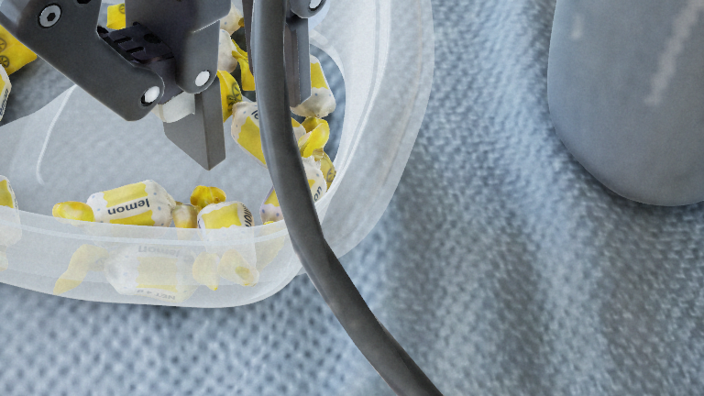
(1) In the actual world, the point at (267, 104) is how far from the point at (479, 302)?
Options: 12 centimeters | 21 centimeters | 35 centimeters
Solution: 21 centimeters
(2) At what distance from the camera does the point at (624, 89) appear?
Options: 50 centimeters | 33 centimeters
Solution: 33 centimeters
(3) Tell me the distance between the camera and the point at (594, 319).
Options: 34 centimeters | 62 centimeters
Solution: 34 centimeters
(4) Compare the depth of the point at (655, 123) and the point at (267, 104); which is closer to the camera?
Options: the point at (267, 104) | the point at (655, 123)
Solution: the point at (267, 104)
